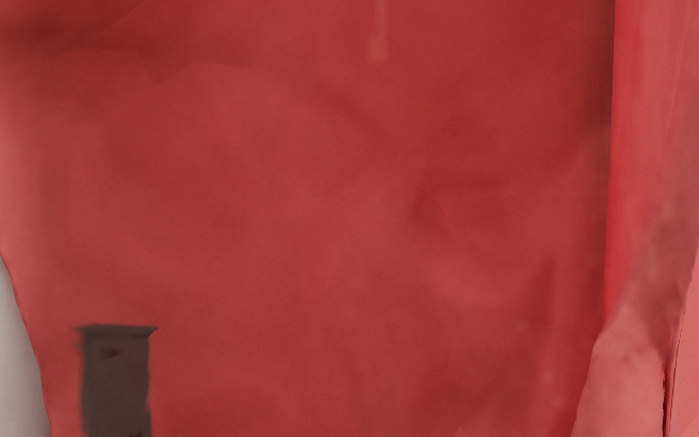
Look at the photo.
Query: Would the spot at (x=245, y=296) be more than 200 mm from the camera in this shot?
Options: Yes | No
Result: Yes
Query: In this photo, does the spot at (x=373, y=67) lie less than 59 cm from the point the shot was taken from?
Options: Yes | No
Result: Yes
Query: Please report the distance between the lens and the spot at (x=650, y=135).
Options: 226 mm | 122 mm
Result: 226 mm
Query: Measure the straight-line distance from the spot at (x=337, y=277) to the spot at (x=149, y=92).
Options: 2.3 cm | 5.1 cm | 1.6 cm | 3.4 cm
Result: 5.1 cm
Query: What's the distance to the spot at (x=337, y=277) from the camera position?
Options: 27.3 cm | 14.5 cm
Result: 27.3 cm
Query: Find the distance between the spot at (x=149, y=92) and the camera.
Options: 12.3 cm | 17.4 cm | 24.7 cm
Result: 24.7 cm
